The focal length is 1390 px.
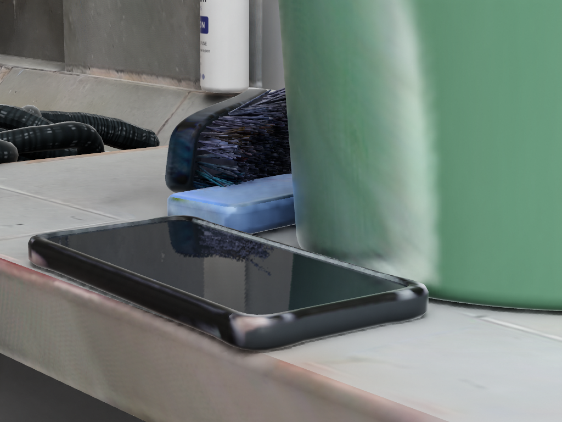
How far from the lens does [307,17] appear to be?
22.81 inches

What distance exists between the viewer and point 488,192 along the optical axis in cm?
53.5

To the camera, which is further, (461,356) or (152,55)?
(152,55)

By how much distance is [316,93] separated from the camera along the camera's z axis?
0.583 metres

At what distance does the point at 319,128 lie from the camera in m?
0.587

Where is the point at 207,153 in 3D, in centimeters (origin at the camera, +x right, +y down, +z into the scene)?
(-3.9, -3.1, 74.0)

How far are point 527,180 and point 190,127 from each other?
0.252 metres

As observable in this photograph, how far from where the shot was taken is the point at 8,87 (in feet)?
5.176

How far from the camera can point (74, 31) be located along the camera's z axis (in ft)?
4.959

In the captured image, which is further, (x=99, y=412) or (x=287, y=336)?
(x=99, y=412)

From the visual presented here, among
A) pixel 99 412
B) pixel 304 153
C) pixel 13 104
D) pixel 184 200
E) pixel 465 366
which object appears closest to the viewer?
pixel 465 366

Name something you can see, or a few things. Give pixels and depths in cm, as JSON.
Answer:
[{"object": "black phone", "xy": [188, 252], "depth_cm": 60.1}, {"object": "white bottle", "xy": [232, 31], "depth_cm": 127.7}]

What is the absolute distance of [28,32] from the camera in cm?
170.7

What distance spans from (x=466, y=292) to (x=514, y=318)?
0.022 meters

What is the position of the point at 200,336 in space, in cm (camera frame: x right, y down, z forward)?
(-3.0, 4.7, 51.9)

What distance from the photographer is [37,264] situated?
2.028 ft

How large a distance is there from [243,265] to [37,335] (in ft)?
0.342

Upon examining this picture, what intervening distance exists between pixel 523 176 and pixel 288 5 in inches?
5.35
